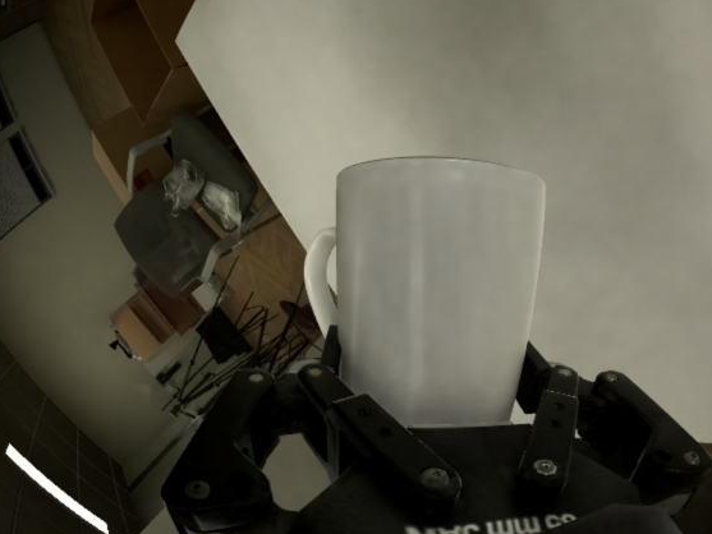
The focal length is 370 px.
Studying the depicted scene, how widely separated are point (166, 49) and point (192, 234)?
805 millimetres

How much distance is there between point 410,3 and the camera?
23.3cm

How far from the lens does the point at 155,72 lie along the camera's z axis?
1.292 m

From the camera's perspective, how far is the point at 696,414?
280mm

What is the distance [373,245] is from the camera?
4.51 inches

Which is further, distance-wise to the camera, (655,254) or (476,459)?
(655,254)

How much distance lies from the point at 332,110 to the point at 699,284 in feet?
1.288

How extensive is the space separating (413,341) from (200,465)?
0.231ft

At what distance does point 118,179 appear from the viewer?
151.0 cm

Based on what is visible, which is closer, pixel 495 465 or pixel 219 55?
pixel 495 465

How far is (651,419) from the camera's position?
7.9 cm

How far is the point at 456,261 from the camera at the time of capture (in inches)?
4.11

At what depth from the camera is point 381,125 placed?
13.21 inches

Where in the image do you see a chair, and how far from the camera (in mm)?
(155, 248), 1420 mm

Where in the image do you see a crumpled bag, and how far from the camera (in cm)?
(188, 184), 128.2 cm

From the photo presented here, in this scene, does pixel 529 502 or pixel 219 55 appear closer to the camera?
pixel 529 502

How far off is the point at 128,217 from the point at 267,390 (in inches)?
64.17

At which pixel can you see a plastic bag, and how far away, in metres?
(220, 203), 1.332 metres

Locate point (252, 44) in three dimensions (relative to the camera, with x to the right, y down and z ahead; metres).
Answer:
(-0.123, -0.257, 0.359)

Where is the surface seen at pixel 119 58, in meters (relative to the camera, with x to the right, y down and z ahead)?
(-1.036, -0.893, 1.174)
